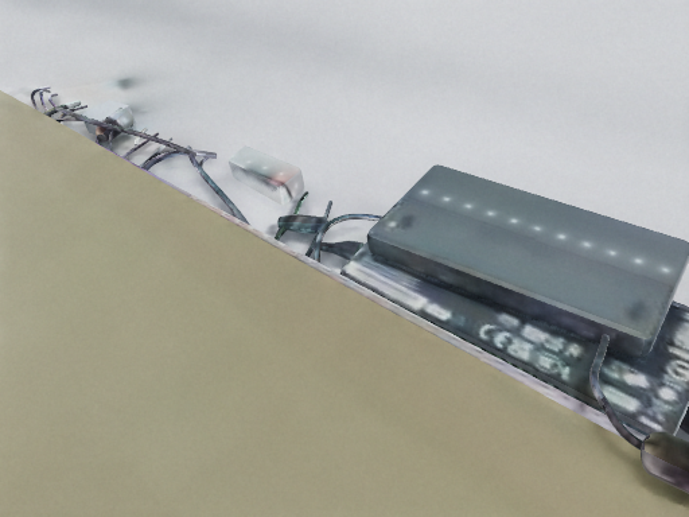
### Please tell me whether the dark grey box seen at 646,269 or point 15,225 is farther from the camera.
Farther: point 15,225

### Determine whether point 401,322 is positioned at a distance of less than 20 cm from the camera.
no

### Is it point 255,481 or point 167,15 that's farther from the camera?
Probably point 167,15.

### I'm wondering how far the dark grey box seen at 646,269 is from point 443,238.
Approximately 10.6 cm.

### Pick the nearer of point 151,454 and point 443,238.
Point 151,454, I think.

### Along the viewing direction, how far away is point 514,430?
Maybe 23.0 cm.

